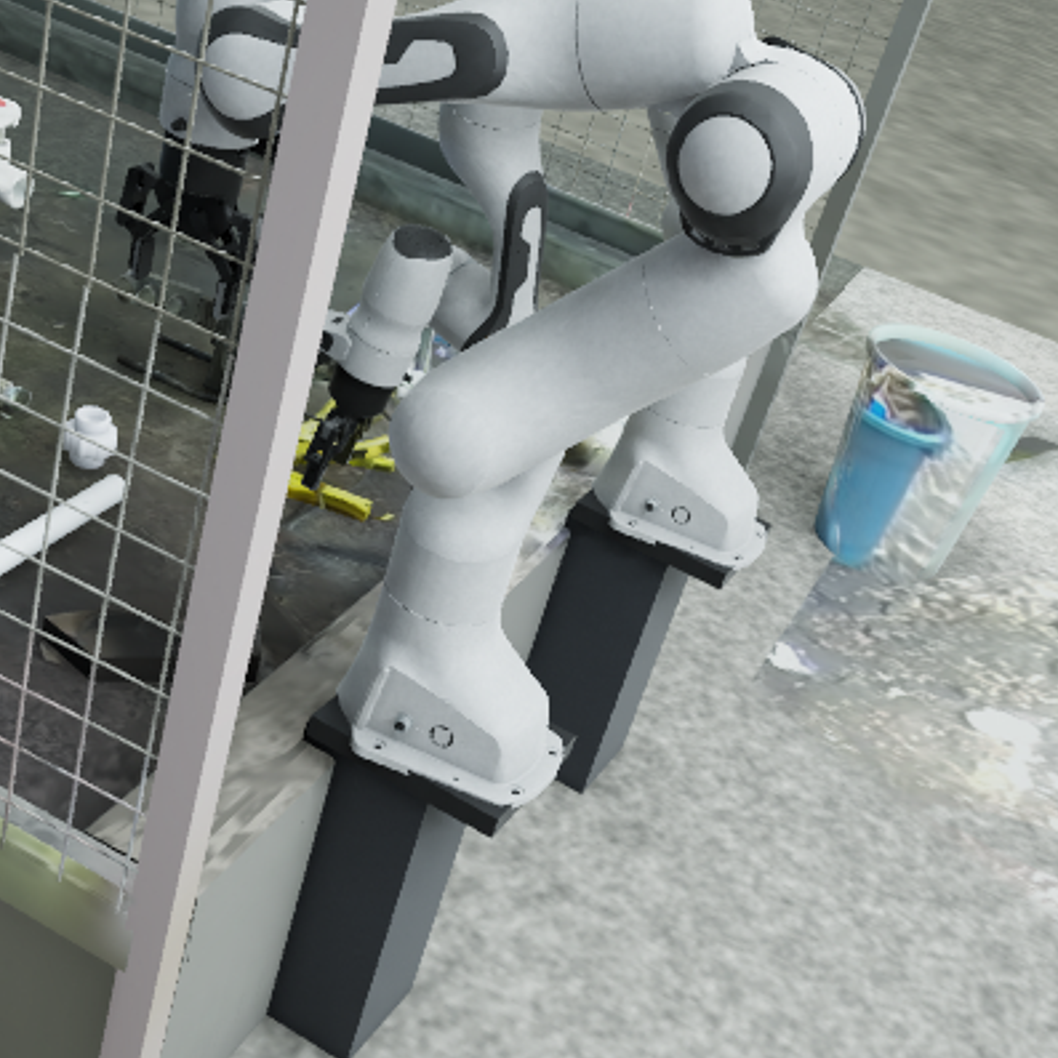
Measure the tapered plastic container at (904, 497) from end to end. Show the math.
True size ~ 45.1 cm
Edges: (886, 578), (965, 341)
Size in pixels = sqrt((965 - 886)**2 + (578 - 341)**2) = 250 px
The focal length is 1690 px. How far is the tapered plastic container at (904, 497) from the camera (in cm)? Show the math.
Depth = focal length * true size / size in pixels = 1690 * 45.1 / 250 = 304.9 cm
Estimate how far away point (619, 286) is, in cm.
130.9
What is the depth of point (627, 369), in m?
1.314
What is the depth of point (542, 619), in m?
2.152
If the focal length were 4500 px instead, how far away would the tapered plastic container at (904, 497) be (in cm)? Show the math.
Depth = focal length * true size / size in pixels = 4500 * 45.1 / 250 = 811.8 cm
